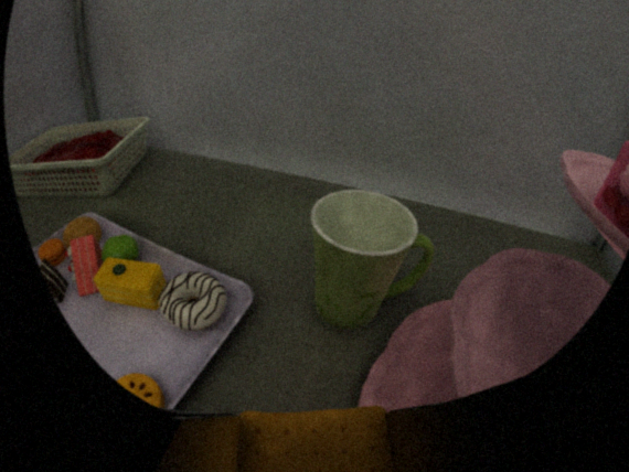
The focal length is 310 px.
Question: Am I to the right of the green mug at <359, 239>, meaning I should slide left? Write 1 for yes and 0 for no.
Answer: 0

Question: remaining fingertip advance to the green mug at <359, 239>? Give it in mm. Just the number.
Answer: 209

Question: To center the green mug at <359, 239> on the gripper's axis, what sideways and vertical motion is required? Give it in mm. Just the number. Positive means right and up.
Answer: [61, 20]

